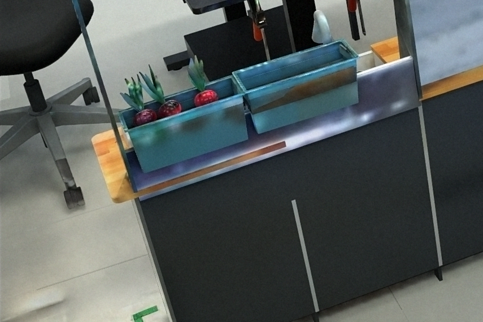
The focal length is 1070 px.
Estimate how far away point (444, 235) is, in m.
2.657
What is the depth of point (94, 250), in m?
3.110
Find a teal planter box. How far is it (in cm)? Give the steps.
Pixel: (316, 75)
Edge pixels: (244, 103), (356, 68)
Apparent size = √((356 − 244)² + (103 − 68)²) = 117 px
Actual size ≈ 25.1 cm
Distance from the camera = focal length × actual size / apparent size = 1070 × 25.1 / 117 = 229.5 cm
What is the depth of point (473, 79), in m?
2.448
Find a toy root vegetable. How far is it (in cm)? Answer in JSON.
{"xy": [136, 104], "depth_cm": 225.6}
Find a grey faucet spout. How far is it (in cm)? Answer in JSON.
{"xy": [317, 37], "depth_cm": 245.4}
